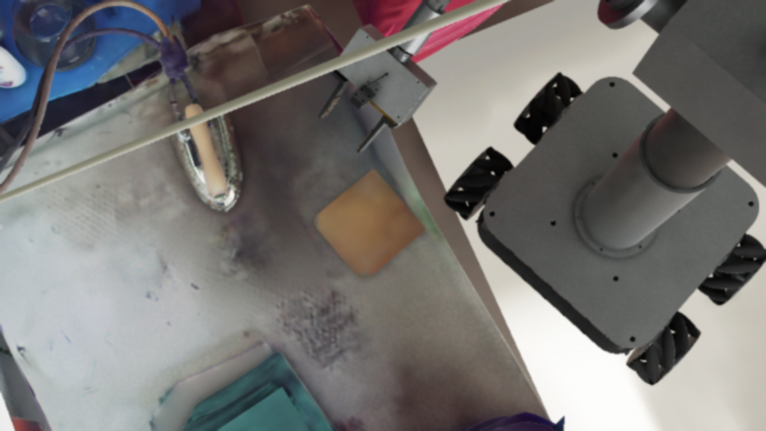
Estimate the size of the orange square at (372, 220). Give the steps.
Physical size ~ 15.6 cm
Opposite edges: (336, 251), (399, 198)
Size in the image = sqrt((399 - 336)**2 + (251 - 198)**2) = 82 px
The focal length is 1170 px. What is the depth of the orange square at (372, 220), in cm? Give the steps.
Depth = focal length * physical size / size in the image = 1170 * 15.6 / 82 = 222.6 cm
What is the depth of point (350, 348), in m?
2.158
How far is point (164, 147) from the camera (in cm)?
223.0
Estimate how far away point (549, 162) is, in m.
2.703
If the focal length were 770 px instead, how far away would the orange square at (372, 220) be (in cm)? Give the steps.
Depth = focal length * physical size / size in the image = 770 * 15.6 / 82 = 146.5 cm
